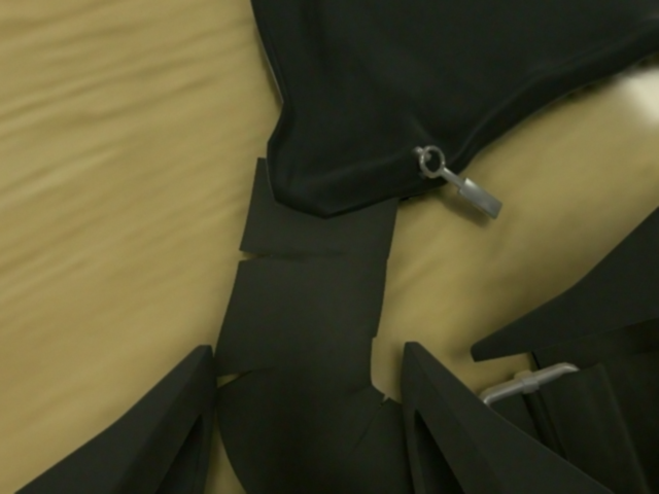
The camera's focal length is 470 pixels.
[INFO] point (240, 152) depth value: 133 mm
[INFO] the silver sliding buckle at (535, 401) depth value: 109 mm
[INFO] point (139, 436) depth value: 68 mm
